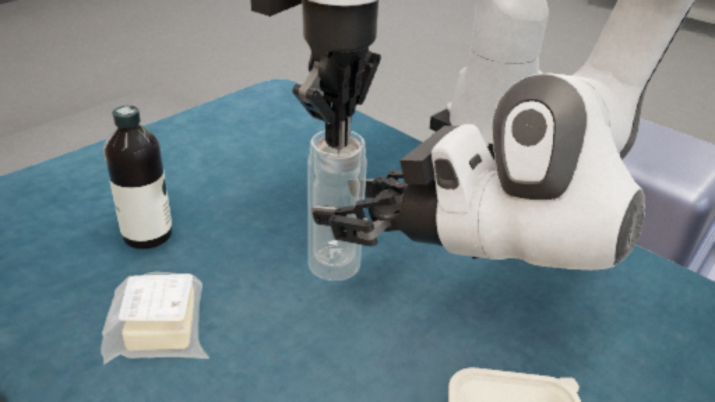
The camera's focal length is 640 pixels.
Which is the far one, the spot at pixel [377, 217] or the spot at pixel [594, 108]?
[A] the spot at pixel [377, 217]
[B] the spot at pixel [594, 108]
-> A
Which is the far one, the spot at pixel [419, 217] or the dark bottle at [131, 172]?
[A] the spot at pixel [419, 217]
[B] the dark bottle at [131, 172]
-> B
Which is the far one, the spot at pixel [666, 193] or the spot at pixel [362, 78]?
[A] the spot at pixel [362, 78]
[B] the spot at pixel [666, 193]
-> B
Which is the far one, the spot at pixel [331, 207] or the spot at pixel [524, 243]?
[A] the spot at pixel [331, 207]
[B] the spot at pixel [524, 243]
-> A
I'm wondering how far the dark bottle at [131, 172] is from the spot at pixel [377, 217].
[A] 65 cm
[B] 30 cm
[C] 140 cm
-> B
